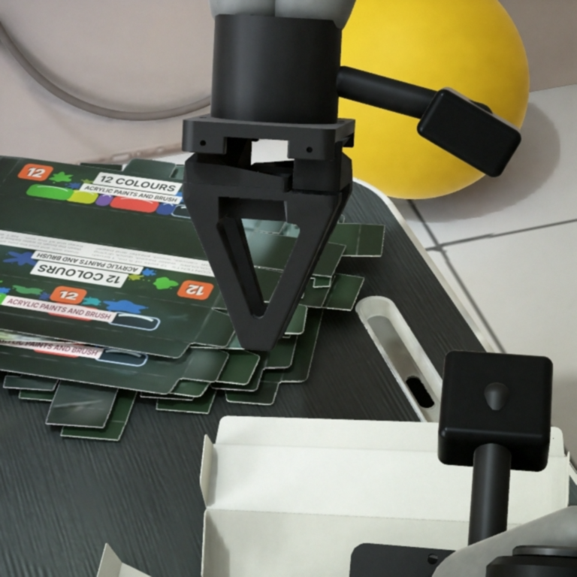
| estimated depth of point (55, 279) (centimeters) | 97 |
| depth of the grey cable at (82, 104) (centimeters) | 150 |
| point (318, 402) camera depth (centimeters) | 91 |
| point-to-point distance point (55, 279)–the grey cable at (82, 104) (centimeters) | 55 |
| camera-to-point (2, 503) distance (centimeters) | 86 |
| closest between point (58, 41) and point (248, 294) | point (248, 294) |
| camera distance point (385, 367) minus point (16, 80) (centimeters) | -57 |
